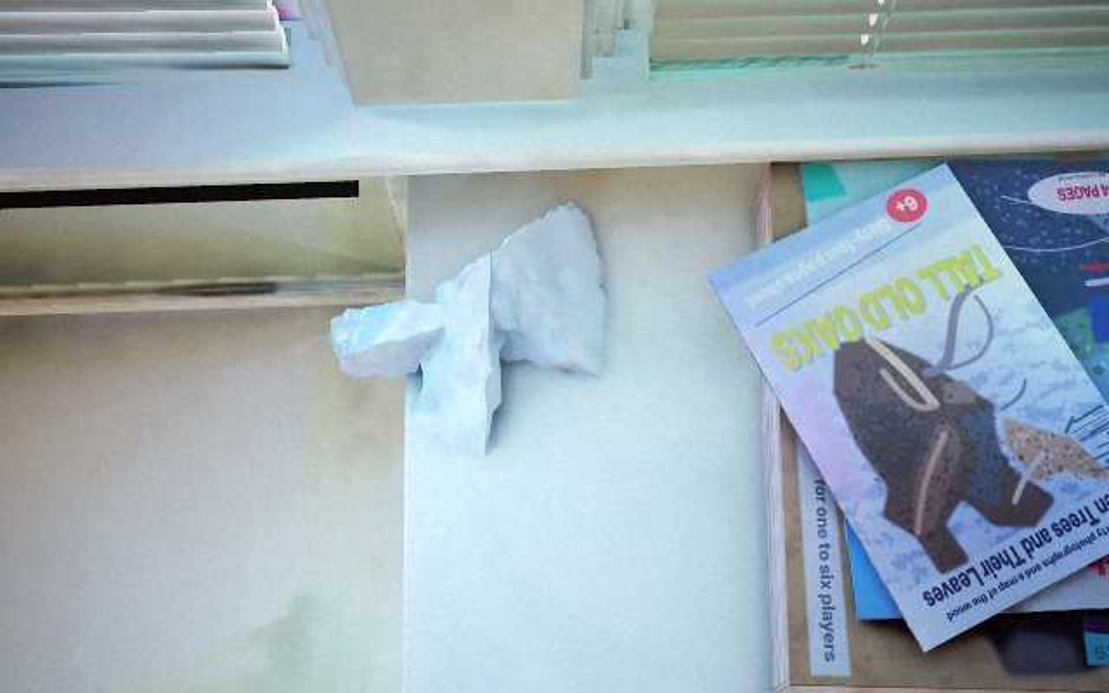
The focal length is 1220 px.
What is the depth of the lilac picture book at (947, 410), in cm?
63.4
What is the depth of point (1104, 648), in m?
0.604
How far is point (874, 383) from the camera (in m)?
0.642
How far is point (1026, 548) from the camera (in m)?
0.613
